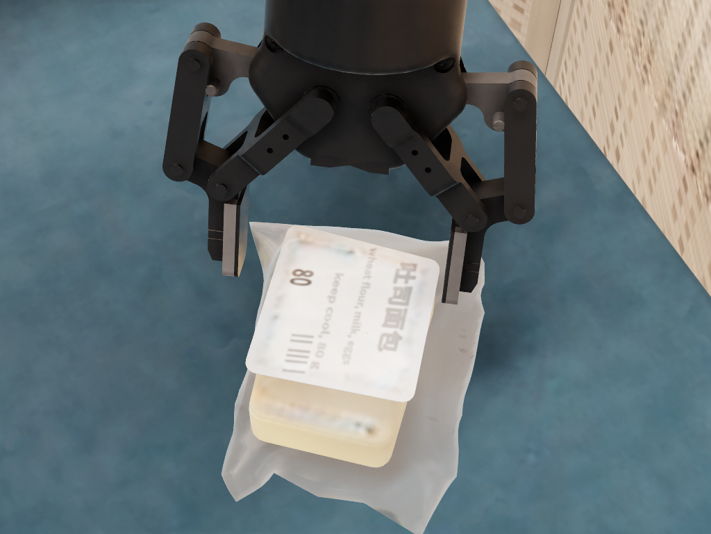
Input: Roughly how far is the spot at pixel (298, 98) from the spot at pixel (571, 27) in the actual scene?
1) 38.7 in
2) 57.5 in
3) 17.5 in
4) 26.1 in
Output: 4
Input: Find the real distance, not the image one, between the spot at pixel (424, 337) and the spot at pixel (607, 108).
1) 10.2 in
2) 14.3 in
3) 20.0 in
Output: 3
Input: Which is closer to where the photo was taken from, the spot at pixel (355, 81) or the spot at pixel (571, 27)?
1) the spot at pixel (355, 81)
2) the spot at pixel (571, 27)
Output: 1
